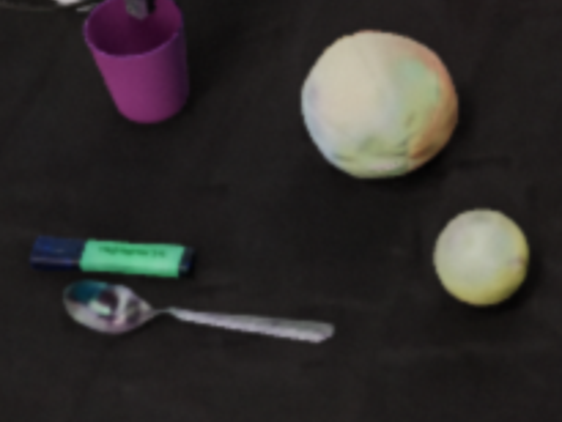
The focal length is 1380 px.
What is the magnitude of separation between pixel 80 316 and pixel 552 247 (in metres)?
0.33

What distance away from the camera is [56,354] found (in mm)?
958

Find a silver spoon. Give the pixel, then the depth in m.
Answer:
[105,297], 0.973 m

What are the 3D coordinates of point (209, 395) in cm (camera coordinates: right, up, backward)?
(-4.7, -12.2, -92.1)

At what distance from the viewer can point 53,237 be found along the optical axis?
1028 mm

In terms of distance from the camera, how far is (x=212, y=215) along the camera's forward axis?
1.02 meters

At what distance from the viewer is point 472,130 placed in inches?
41.24

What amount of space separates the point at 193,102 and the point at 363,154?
0.627 feet

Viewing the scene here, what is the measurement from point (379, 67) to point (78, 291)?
0.26 meters

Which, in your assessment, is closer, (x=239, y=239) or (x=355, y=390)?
(x=355, y=390)

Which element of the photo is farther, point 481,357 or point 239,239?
point 239,239

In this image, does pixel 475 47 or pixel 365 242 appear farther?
pixel 475 47

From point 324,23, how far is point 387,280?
0.910ft

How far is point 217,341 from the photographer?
37.35 inches

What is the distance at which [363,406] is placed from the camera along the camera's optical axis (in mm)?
901

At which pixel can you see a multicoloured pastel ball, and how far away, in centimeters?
(396,108), 95.2 centimeters

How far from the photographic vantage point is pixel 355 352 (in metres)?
0.93

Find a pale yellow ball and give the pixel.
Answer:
[475, 272]

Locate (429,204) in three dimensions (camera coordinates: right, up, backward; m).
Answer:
(0.108, 0.005, -1.005)

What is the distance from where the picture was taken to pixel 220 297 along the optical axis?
0.97 meters
